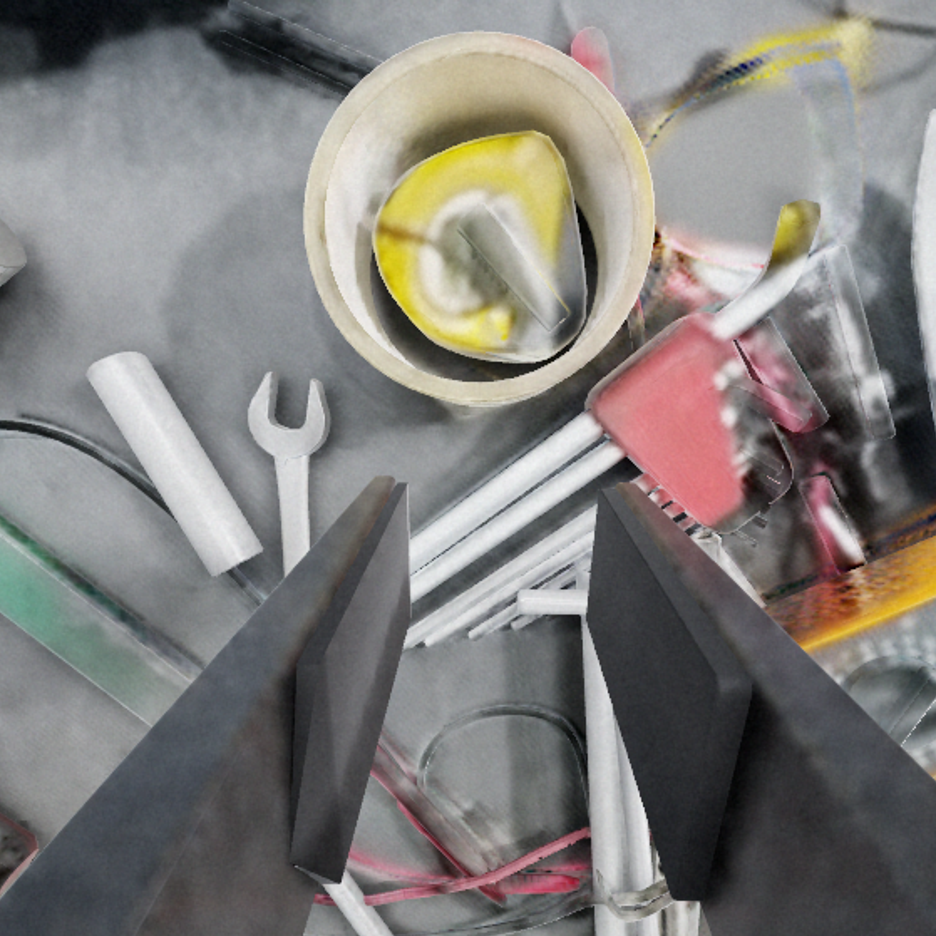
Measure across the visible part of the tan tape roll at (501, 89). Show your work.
Real span ≈ 9.0 cm
Edges: (397, 381), (562, 52)
Span in the image = √((562 - 397)² + (381 - 52)²) = 368 px
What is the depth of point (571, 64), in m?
0.12
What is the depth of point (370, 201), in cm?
15.9
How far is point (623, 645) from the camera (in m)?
0.07
